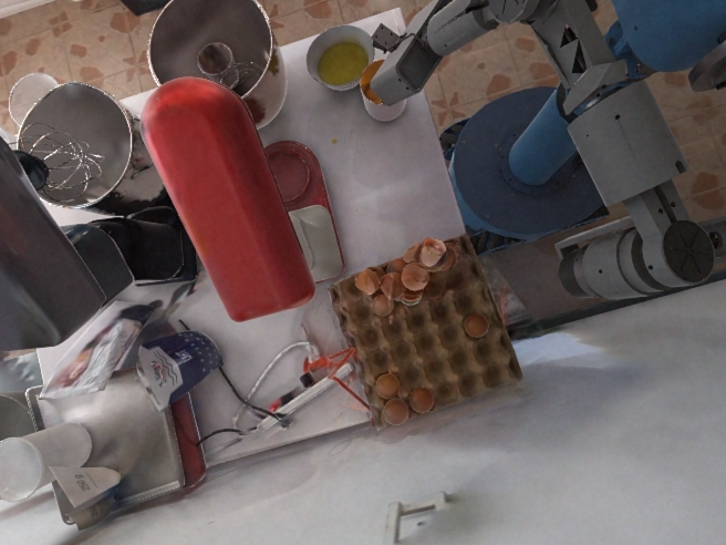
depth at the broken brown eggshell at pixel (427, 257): 59 cm
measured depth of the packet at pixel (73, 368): 64 cm
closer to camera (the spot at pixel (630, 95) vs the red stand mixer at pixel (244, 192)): the spot at pixel (630, 95)
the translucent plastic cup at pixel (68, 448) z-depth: 63 cm
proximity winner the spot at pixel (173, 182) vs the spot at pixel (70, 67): the spot at pixel (173, 182)
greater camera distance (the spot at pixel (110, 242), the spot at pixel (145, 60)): the spot at pixel (145, 60)
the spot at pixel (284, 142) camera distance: 76 cm
